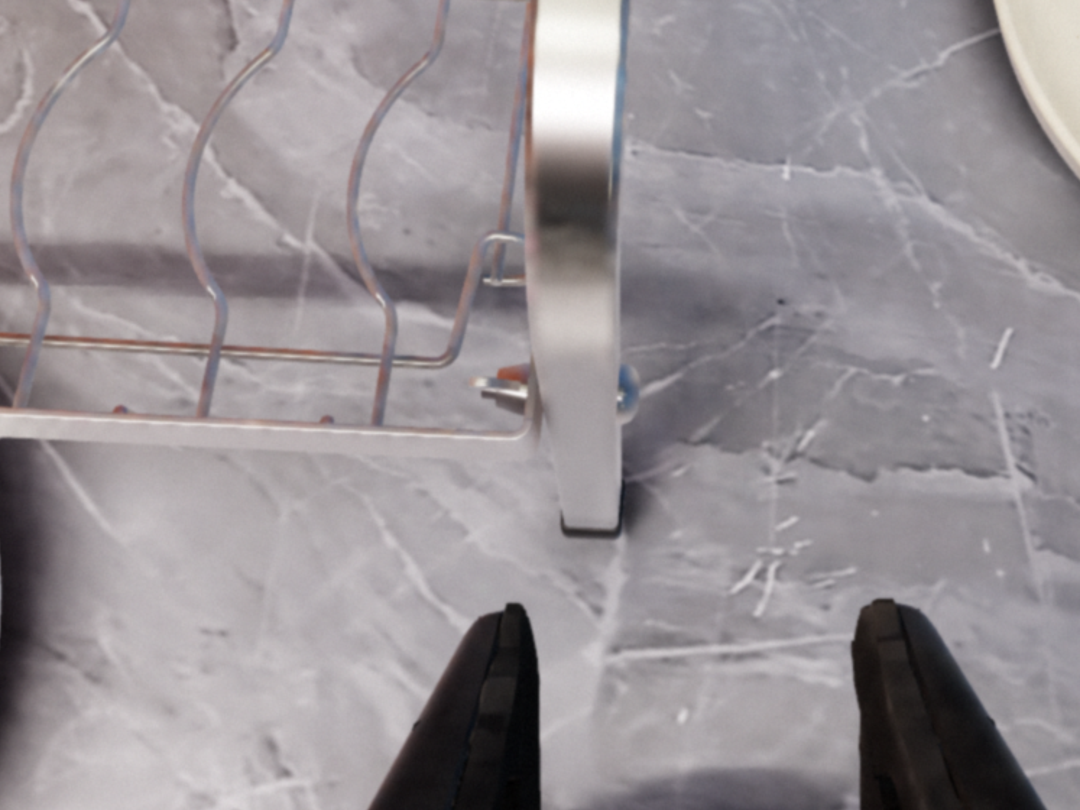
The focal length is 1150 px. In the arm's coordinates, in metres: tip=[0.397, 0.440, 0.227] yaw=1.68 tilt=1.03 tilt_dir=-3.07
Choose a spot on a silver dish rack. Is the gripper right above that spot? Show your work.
Silver dish rack: pixel (586, 106)
Spot straight below the gripper: (656, 731)
Gap right in the image ≈ -0.013 m
Gap up in the image ≈ 0.066 m
Image right, in the arm's axes = (cos(yaw), sin(yaw)) = (cos(1.68), sin(1.68)) = (-0.109, 0.994)
Image up, in the arm's axes = (-sin(yaw), cos(yaw)) = (-0.994, -0.109)
Move = gap right · image right + gap up · image up = -0.013 · (-0.109, 0.994) + 0.066 · (-0.994, -0.109) = (-0.064, -0.020) m
Goal = tip + move = (0.397, 0.440) + (-0.064, -0.020) = (0.333, 0.420) m
Length of the move = √((-0.064)² + (-0.020)²) = 0.067 m
Lined up (within 0.02 m)? 0.067 ≥ 0.02, so no
